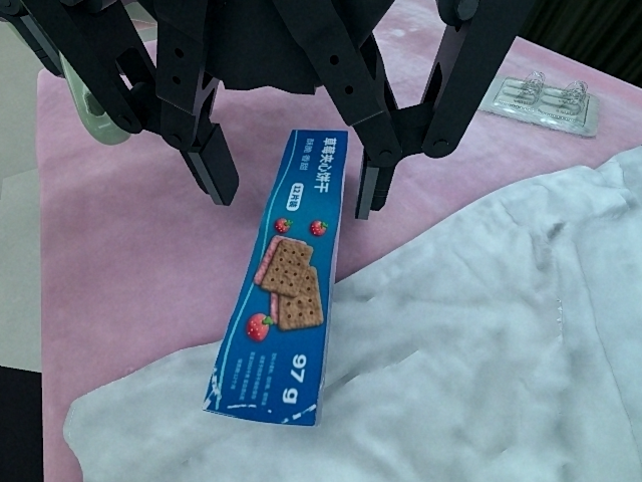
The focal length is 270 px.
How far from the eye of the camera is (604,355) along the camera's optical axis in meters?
0.16

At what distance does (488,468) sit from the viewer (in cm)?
14.0

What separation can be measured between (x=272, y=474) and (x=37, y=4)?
0.671 feet

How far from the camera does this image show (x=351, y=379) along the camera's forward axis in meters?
0.16

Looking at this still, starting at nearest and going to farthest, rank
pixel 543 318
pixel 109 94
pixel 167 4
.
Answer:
1. pixel 167 4
2. pixel 109 94
3. pixel 543 318

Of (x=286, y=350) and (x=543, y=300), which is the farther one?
(x=543, y=300)

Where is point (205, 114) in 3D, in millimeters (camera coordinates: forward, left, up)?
(119, 51, 55)

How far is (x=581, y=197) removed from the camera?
0.766 feet

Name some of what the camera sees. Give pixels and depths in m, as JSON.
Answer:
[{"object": "blue box", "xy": [285, 280], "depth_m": 0.153}]

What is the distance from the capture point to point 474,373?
0.17 m

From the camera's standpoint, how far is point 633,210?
232 millimetres

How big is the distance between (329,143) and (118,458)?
234 millimetres

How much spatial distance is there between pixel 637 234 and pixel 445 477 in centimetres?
24.1

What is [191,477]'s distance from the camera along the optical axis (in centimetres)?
13.9

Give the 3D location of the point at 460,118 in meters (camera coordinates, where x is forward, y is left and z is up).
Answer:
(0.087, -0.045, 0.039)

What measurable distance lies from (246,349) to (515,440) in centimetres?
14.7

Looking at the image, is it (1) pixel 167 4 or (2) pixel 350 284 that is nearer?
(1) pixel 167 4

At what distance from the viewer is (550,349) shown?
0.531 ft
